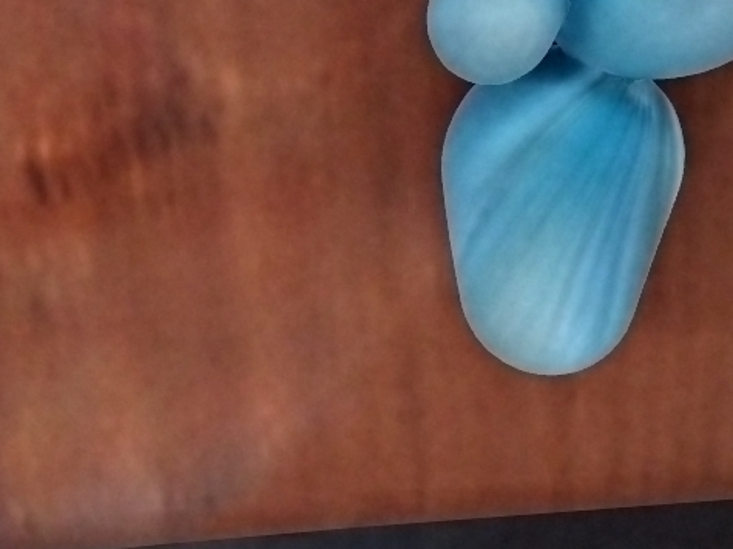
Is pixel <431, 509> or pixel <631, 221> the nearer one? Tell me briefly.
Pixel <631, 221> is nearer the lens.

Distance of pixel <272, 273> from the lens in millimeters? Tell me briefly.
Depth: 204 mm.

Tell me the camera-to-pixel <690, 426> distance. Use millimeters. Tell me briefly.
Roughly 217 mm from the viewpoint.

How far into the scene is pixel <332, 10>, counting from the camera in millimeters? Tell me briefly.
It's roughly 192 mm from the lens.

